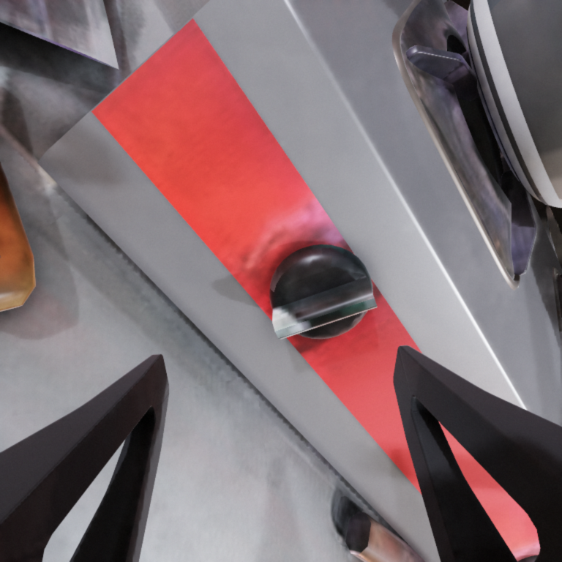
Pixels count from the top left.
For this image, determine the depth of the surface at column 276, row 483. Give it in centimetres. Digits only.
24.7
The stove knob at column 317, row 306 is how far from the camera? Give it in centimetres. Digits only.
17.5
Is the surface at column 543, row 104 in front of the surface at column 402, row 411, as seen from the camera? (yes/no)
No.
Along the viewing direction, how far away is the surface at column 181, row 21? Give it in centimetres. Digits only.
28.8
Depth-wise, the surface at column 142, row 449 or the surface at column 255, row 2: which comes first?
surface at column 142, row 449
What's the depth of the surface at column 272, row 560 in this frame? Give it in centimetres. Digits only.
23.1
